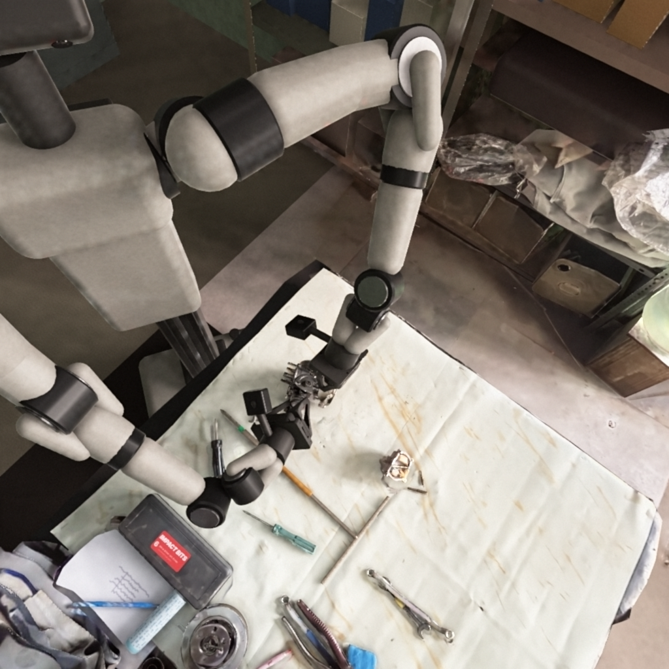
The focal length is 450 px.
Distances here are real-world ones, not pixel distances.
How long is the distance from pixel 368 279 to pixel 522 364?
147.4 centimetres

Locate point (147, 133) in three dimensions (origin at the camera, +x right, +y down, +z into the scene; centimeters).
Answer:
(-22.5, -24.2, 53.8)

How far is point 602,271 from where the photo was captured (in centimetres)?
167.3

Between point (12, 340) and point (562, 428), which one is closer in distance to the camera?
point (12, 340)

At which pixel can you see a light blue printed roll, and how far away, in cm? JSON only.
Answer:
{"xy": [162, 619], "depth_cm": 72.4}

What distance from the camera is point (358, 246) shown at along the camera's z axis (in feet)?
6.854

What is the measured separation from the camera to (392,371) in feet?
3.208

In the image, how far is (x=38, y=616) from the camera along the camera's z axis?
72.4cm

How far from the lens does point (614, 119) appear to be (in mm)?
1270

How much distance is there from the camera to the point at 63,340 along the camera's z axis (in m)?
1.802

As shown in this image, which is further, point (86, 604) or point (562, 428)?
point (562, 428)

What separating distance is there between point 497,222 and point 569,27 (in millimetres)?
758

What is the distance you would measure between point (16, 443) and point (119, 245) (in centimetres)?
141.7

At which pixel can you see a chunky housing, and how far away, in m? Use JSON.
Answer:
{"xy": [402, 460], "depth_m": 0.863}

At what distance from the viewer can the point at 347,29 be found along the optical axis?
5.506 feet

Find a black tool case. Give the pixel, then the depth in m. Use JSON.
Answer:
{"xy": [170, 530], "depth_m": 0.778}

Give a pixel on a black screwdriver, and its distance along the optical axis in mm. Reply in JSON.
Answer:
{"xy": [217, 447], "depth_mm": 864}

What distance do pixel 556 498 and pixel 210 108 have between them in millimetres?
907

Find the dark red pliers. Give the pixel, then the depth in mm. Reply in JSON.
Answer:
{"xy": [317, 626], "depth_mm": 760}

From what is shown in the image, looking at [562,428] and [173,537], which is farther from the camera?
[562,428]

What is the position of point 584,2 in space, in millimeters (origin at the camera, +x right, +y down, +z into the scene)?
(676, -897, 1208)

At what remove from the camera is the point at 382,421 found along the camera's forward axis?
3.051ft
